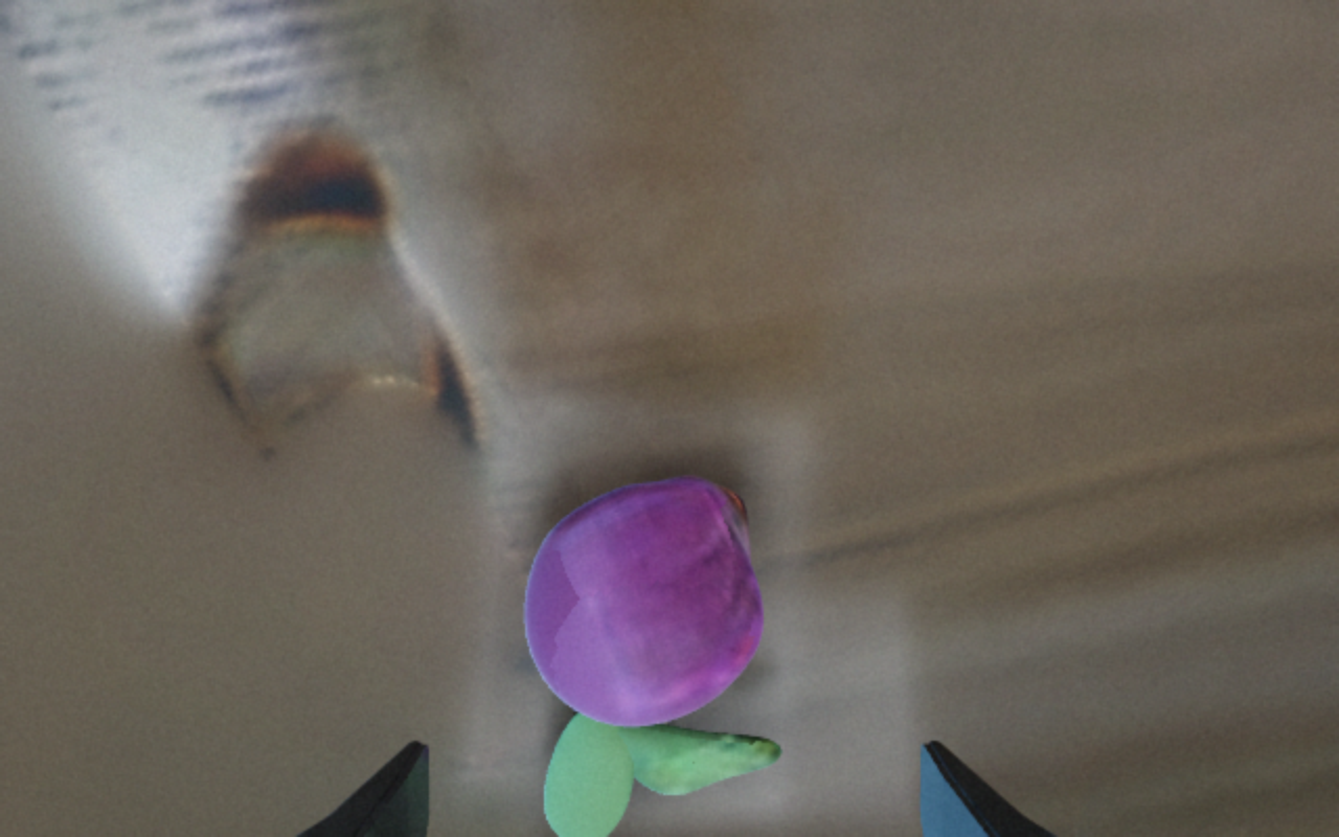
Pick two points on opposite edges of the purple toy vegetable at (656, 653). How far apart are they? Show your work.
True size: about 4.6 cm
Edges: (537, 669), (759, 641)
Apparent size = sqrt((759 - 537)^2 + (669 - 641)^2) = 224 px
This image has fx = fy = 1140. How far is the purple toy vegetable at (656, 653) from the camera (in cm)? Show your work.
Depth = focal length * true size / apparent size = 1140 * 4.6 / 224 = 23.4 cm
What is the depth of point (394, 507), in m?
0.256
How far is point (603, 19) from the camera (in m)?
0.213
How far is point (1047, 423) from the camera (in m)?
0.248
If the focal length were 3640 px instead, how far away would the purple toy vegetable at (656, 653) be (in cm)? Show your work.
Depth = focal length * true size / apparent size = 3640 * 4.6 / 224 = 74.8 cm
